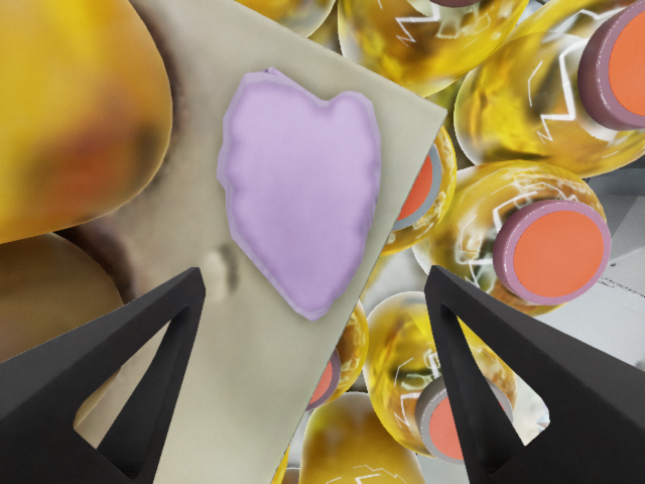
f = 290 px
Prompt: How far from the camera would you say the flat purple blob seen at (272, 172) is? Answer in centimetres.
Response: About 14.7 centimetres from the camera.

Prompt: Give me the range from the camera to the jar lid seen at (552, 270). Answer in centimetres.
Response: Close to 19.5 centimetres.

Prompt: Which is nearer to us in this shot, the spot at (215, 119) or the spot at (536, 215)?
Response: Going with the spot at (215, 119).

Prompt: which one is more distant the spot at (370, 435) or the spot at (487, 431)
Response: The spot at (370, 435) is the more distant one.

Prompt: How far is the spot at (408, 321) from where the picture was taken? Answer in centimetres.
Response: Roughly 25.8 centimetres from the viewpoint.

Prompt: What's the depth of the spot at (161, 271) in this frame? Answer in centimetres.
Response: 17.2 centimetres or so.

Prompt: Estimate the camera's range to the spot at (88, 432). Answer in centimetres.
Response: It's 19.3 centimetres away.

